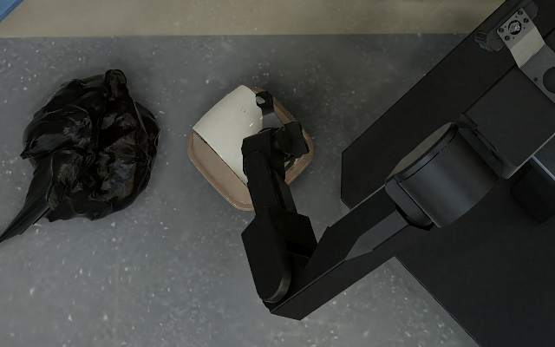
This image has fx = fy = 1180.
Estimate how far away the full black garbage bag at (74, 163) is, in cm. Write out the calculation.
True size ≈ 26.5 cm
Opposite edges: (57, 89), (87, 218)
Apparent size = √((87 - 57)² + (218 - 89)²) = 132 px
Distance = focal length × true size / apparent size = 1180 × 26.5 / 132 = 236.9 cm
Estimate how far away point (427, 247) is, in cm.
214.0
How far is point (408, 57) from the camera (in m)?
2.45
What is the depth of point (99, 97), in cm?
231.5
